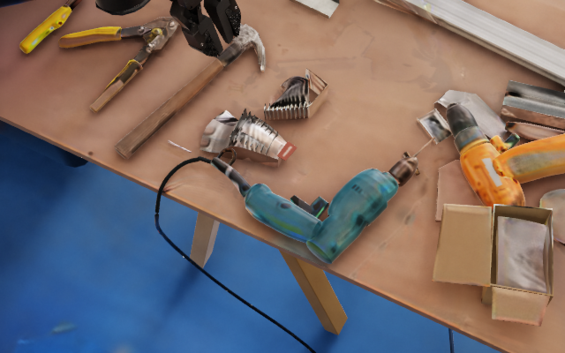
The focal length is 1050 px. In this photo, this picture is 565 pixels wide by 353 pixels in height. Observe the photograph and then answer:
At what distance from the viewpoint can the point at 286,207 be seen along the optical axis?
5.124ft

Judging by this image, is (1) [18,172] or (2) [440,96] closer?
(2) [440,96]

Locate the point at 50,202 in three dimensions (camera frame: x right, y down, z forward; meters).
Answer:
(-0.537, 0.060, 2.432)

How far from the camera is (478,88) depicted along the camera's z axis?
1.695 metres

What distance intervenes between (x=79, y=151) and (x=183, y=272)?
0.705m

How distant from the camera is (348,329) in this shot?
2262mm

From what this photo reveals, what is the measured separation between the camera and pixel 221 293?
7.595ft

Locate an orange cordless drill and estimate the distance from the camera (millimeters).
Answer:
(492, 175), 1565 millimeters

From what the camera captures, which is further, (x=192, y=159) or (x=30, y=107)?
(x=30, y=107)

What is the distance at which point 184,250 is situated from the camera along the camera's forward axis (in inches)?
93.04

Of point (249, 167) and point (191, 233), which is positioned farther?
point (191, 233)

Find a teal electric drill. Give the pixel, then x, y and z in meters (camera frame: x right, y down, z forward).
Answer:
(351, 204), at (0.103, 0.041, 1.559)

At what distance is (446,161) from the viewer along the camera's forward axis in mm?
1645

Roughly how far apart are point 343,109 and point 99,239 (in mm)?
899

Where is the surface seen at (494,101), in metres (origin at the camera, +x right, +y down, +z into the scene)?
(0.340, -0.120, 1.683)

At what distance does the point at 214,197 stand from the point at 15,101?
1.260 feet

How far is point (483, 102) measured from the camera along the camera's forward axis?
1666mm

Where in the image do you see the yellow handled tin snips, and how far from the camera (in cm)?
[164, 33], 175.5 cm

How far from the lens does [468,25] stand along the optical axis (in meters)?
1.701

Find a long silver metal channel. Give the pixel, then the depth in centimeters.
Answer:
(479, 26), 170.0 centimeters

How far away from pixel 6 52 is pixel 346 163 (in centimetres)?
61.3
